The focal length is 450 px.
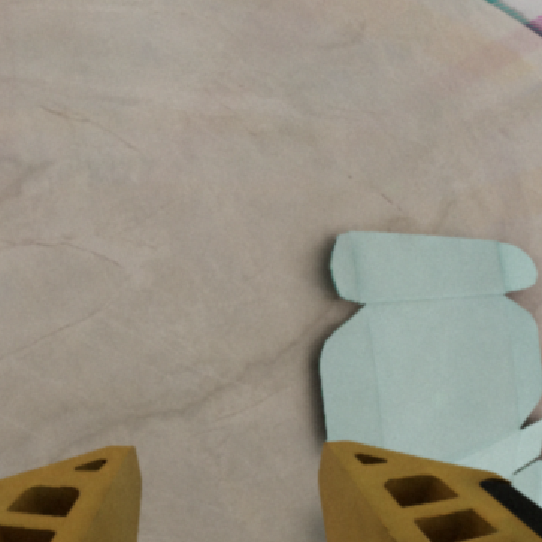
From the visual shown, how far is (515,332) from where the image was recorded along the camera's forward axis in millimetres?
301

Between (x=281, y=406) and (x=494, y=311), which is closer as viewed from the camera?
(x=281, y=406)

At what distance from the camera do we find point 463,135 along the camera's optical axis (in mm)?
320

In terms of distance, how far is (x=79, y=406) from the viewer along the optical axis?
0.540 ft

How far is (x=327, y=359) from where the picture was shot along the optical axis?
21.4 cm

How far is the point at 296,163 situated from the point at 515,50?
0.38 m

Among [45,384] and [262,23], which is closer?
[45,384]

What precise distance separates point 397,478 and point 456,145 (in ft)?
0.98

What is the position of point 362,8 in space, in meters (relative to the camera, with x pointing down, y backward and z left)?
(-0.197, -0.294, -0.071)

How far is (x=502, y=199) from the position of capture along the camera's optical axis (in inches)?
13.04

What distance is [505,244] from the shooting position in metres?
0.31

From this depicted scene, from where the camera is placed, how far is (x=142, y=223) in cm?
19.1

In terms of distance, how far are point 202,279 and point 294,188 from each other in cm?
7.2

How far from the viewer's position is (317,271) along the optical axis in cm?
23.0

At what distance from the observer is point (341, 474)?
7.6 centimetres

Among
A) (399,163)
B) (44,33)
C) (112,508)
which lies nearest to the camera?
(112,508)

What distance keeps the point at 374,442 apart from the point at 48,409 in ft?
0.52

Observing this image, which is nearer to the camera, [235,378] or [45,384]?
[45,384]

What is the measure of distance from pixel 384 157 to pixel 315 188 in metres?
0.06

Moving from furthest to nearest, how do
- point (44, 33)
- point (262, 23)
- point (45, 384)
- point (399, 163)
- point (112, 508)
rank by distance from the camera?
point (399, 163)
point (262, 23)
point (44, 33)
point (45, 384)
point (112, 508)

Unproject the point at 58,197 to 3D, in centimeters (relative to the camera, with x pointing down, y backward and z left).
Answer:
(-3.2, -17.5, 8.9)

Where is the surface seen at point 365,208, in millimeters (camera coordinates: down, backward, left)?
(-36, -254, -54)

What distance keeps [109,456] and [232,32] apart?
9.19 inches
